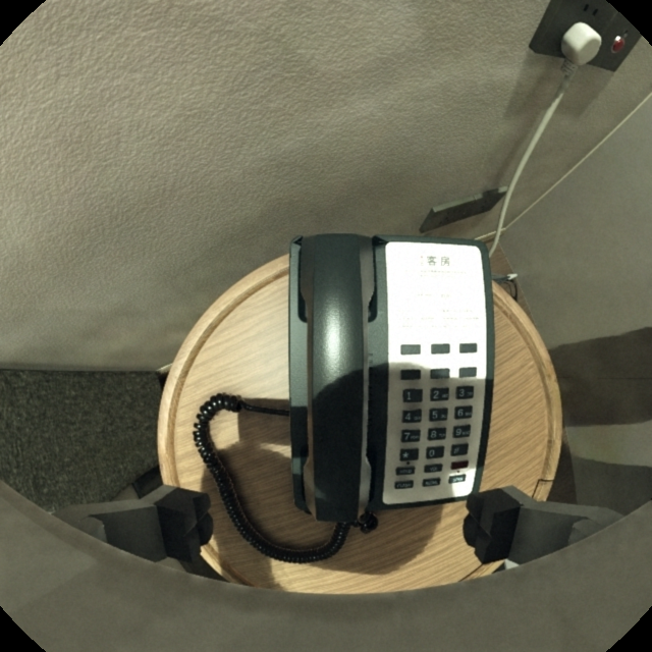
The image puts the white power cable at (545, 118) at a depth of 18.5 centimetres.
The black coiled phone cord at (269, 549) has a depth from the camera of 21.0 centimetres.
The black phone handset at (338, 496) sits 16.5 centimetres from the camera.
